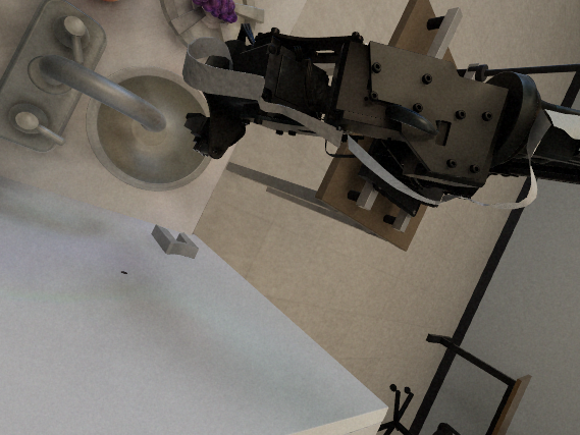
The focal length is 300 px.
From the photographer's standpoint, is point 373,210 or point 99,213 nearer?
point 99,213

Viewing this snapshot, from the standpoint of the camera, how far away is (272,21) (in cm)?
46.3

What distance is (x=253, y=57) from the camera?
6.16 inches

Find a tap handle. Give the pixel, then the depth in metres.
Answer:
(27,116), 0.287 metres

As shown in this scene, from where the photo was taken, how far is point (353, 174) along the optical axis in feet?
1.698

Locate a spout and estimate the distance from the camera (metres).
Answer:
[77,76], 0.227 metres

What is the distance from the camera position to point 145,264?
27.4cm

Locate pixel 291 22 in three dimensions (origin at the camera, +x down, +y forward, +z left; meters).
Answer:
(-0.317, 0.481, -0.004)

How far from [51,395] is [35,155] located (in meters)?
0.337

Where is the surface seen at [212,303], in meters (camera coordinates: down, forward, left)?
(0.074, 0.257, 0.065)

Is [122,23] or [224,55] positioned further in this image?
[122,23]

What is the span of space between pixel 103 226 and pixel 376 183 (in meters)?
0.378

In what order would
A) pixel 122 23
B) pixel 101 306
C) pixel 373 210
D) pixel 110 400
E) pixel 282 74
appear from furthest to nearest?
1. pixel 373 210
2. pixel 122 23
3. pixel 101 306
4. pixel 282 74
5. pixel 110 400

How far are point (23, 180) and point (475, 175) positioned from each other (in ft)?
1.446

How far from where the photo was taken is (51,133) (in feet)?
0.994

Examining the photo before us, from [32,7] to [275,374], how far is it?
419 mm

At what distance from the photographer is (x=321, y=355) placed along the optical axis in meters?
0.254

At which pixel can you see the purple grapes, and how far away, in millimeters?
(222,9), 370 millimeters

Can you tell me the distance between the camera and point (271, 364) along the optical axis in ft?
0.660

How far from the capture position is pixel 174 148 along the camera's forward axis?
47.9 centimetres
